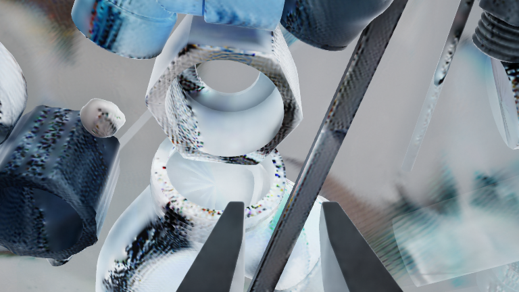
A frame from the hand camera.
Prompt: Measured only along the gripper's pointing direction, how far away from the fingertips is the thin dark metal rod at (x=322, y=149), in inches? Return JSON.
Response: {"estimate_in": 1.5}

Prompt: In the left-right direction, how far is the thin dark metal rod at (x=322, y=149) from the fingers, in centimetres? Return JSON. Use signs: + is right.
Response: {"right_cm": 1.5}

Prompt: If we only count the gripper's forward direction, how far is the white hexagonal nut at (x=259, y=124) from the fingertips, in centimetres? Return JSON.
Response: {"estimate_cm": 5.2}

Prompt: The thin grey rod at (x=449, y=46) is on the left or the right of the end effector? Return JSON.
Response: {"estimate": "right"}

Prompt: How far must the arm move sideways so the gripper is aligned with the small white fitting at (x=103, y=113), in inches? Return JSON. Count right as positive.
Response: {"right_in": -2.4}

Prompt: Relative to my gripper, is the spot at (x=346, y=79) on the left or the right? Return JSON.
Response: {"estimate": "right"}

